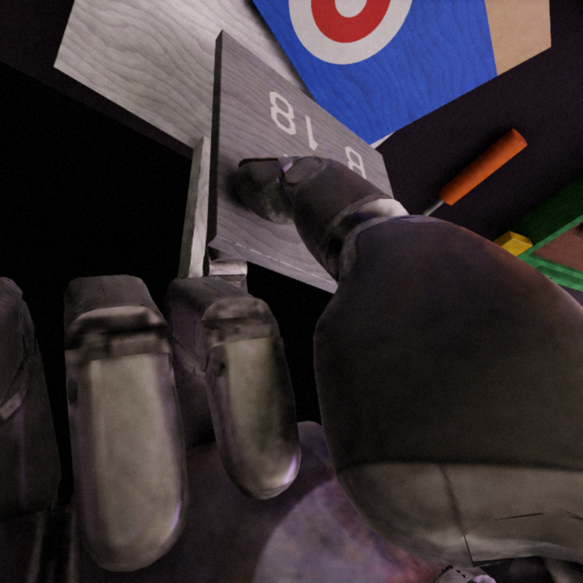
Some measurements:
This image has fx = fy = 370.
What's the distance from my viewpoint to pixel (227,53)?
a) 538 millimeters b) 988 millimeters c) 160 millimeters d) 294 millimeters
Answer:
c) 160 millimeters
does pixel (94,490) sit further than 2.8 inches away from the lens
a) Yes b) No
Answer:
b) No
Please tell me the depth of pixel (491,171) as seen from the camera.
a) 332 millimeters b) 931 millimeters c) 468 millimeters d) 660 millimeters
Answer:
a) 332 millimeters
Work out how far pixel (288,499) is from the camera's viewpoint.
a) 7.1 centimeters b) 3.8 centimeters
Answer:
a) 7.1 centimeters
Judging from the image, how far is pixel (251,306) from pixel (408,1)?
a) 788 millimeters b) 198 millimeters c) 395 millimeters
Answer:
b) 198 millimeters
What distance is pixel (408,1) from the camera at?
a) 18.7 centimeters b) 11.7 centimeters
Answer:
a) 18.7 centimeters
